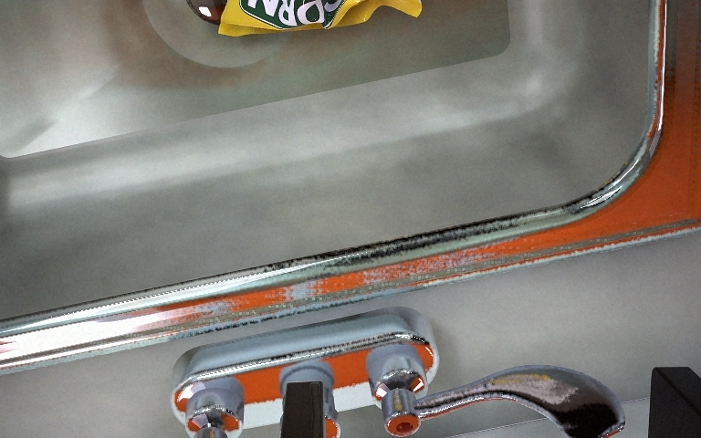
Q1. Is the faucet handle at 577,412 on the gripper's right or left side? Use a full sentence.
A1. Relative to the gripper, the faucet handle at 577,412 is on the right.

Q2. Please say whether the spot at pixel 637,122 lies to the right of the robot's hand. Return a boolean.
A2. true

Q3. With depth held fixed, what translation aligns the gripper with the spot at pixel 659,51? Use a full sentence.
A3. The alignment correction needed for the spot at pixel 659,51 in the gripper frame is 128 millimeters right and 69 millimeters up.

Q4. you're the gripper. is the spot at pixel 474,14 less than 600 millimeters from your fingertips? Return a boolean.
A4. true

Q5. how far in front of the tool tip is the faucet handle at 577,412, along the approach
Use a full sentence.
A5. Projected onto the approach axis, the distance from the fingertips to the faucet handle at 577,412 comes to 193 millimeters.

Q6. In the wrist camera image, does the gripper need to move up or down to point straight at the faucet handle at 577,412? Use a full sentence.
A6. In my own camera frame, to point at the faucet handle at 577,412 I have to go down.

